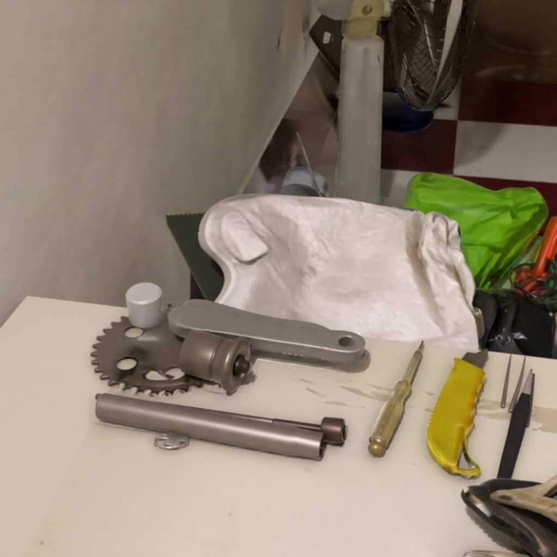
Q1. Where along the depth axis is the standing fan at (x=361, y=164), counting from the camera?
Options: 149.5 centimeters | 238.2 centimeters
A1. 149.5 centimeters

Q2. Where along the depth axis is the spot at (x=524, y=384), counting from the camera?
Options: 17.2 centimeters | 70.4 centimeters | 34.8 centimeters
A2. 70.4 centimeters

Q3. Where along the depth axis is the yellow clear handled screwdriver at (x=386, y=424), counting from the camera?
Options: 64.5 centimeters | 19.7 centimeters | 35.7 centimeters
A3. 64.5 centimeters

Q4. Where along the depth axis is the grey metal tube at (x=183, y=419), counting from the camera?
Options: 113.8 centimeters | 64.7 centimeters | 36.7 centimeters
A4. 64.7 centimeters

